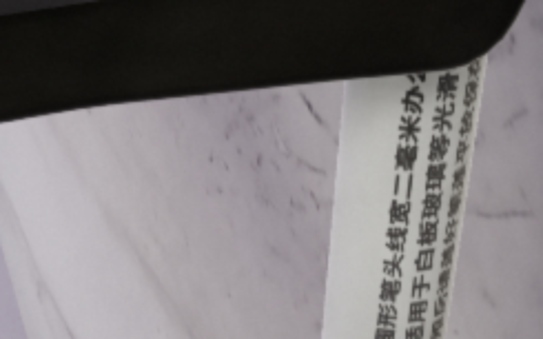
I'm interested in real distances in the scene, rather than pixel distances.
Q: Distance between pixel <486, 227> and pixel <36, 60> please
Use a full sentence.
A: The actual distance between pixel <486, 227> and pixel <36, 60> is close to 0.148 meters.
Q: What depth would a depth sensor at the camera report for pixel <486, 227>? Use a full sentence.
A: In this image, the depth of pixel <486, 227> is roughly 0.222 meters.
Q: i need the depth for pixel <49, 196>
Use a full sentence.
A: In this image, the depth of pixel <49, 196> is roughly 0.488 meters.
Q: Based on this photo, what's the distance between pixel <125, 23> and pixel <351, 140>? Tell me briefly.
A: Pixel <125, 23> and pixel <351, 140> sit about 0.032 meters from each other.
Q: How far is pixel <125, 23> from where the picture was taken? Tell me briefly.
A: Pixel <125, 23> sits 0.088 meters from the camera.
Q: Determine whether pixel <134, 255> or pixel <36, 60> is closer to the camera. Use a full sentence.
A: Comparing how far pixel <134, 255> and pixel <36, 60> are from the camera, the nearer is pixel <36, 60>.
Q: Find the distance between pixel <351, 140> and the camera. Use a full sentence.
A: From the viewpoint of this photo, pixel <351, 140> is 0.112 meters away.
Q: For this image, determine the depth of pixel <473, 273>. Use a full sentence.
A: From where the picture was taken, pixel <473, 273> is about 0.228 meters away.
